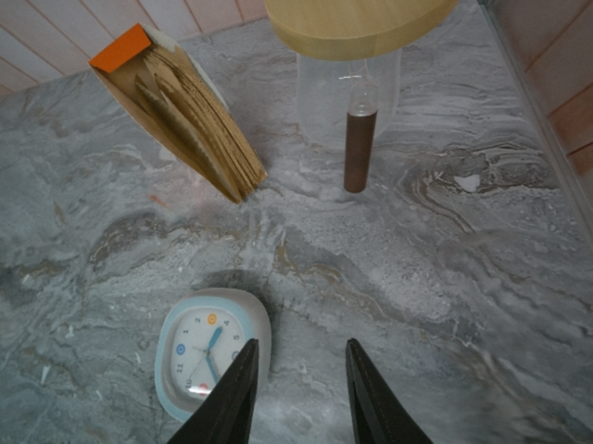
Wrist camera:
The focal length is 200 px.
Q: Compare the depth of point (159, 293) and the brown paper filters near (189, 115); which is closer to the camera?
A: brown paper filters near (189, 115)
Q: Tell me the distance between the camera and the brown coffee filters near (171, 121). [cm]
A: 19.1
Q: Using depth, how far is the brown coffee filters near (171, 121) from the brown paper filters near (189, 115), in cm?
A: 2.9
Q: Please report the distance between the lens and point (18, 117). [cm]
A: 36.5
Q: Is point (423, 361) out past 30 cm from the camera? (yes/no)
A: No.
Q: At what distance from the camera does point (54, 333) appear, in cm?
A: 23.5
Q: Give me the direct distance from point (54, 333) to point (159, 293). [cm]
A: 14.7
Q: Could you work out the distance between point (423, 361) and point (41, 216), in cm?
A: 51.2
